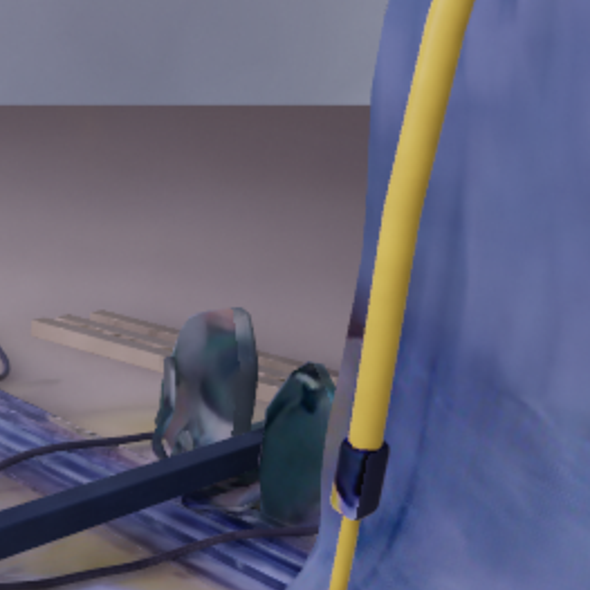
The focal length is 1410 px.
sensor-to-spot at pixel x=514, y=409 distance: 1062 millimeters
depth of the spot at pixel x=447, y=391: 1101 millimeters
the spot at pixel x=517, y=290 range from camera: 1063 millimeters
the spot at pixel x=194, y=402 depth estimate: 1506 millimeters
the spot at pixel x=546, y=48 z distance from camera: 1032 millimeters
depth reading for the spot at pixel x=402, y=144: 684 millimeters
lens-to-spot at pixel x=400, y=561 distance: 1121 millimeters
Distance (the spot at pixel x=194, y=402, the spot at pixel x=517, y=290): 534 millimeters
